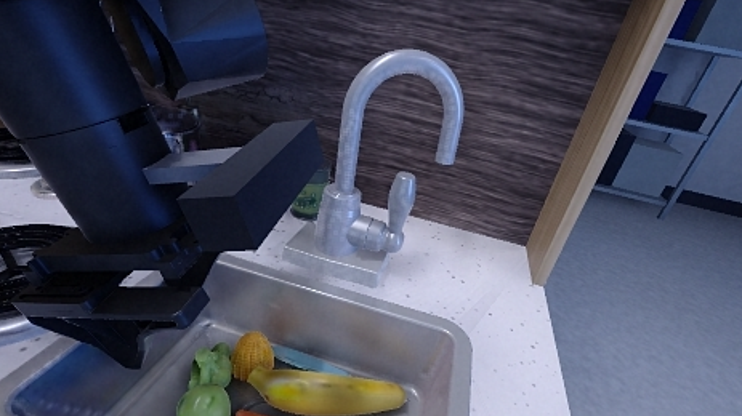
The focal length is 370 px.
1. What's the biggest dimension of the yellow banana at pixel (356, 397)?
approx. 12 cm
